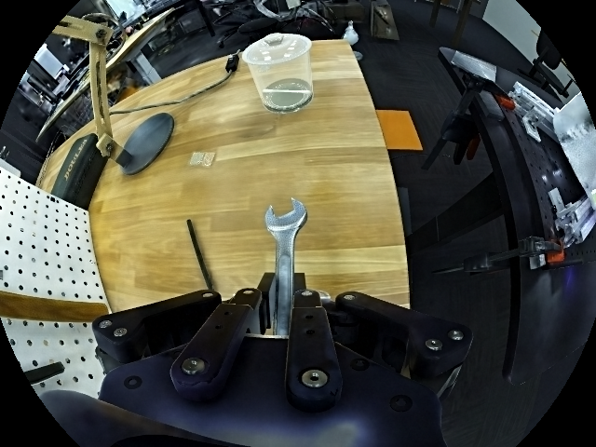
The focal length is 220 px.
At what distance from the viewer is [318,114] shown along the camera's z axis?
0.292m

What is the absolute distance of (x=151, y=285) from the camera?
0.247 m

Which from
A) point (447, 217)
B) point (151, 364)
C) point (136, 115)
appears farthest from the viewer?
point (447, 217)

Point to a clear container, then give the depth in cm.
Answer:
(278, 85), 24.0 cm

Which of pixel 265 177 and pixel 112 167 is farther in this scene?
pixel 112 167

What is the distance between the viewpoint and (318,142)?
0.276m

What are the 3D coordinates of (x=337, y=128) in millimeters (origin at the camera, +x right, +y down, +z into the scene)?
(56, -135, 280)

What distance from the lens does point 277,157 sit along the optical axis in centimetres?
27.7

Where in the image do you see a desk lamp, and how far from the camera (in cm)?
(138,143), 32.8 cm

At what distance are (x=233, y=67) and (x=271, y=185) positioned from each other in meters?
0.305

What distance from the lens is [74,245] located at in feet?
0.773

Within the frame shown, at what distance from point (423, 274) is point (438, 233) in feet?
1.457

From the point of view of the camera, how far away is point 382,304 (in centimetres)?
7.6

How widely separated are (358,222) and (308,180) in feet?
0.259

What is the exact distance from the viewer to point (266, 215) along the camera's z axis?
0.594 ft

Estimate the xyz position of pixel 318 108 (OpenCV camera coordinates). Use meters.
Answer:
(0.031, -0.176, 0.296)

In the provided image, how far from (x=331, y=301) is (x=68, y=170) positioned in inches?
22.51

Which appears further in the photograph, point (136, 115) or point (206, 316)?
point (136, 115)

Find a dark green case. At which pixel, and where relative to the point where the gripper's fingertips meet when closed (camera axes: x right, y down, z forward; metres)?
(82, 174), offset (-0.455, -0.147, 0.149)

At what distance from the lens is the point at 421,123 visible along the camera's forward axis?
1.118 meters
